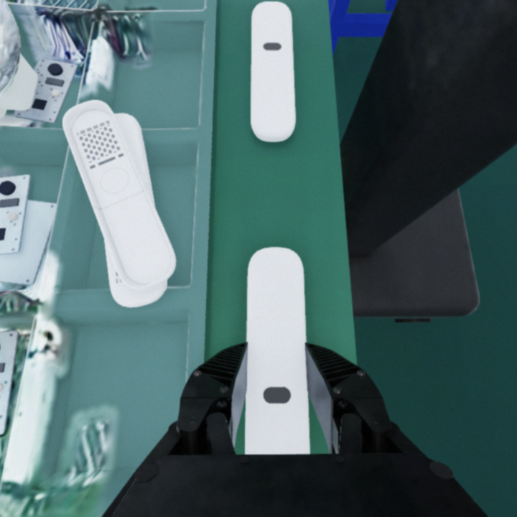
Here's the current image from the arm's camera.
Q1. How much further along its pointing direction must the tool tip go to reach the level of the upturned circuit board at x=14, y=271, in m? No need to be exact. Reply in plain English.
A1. In the gripper's forward direction, the gap from the tips to the upturned circuit board at x=14, y=271 measures 0.03 metres.

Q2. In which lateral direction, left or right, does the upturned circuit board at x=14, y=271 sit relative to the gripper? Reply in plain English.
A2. The lateral correction needed for the upturned circuit board at x=14, y=271 is to the left.

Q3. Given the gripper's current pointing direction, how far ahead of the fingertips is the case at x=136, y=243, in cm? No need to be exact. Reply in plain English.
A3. Along the gripper's pointing direction, the case at x=136, y=243 lies ahead of the fingertips by 1 centimetre.

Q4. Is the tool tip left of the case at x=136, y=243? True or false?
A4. false

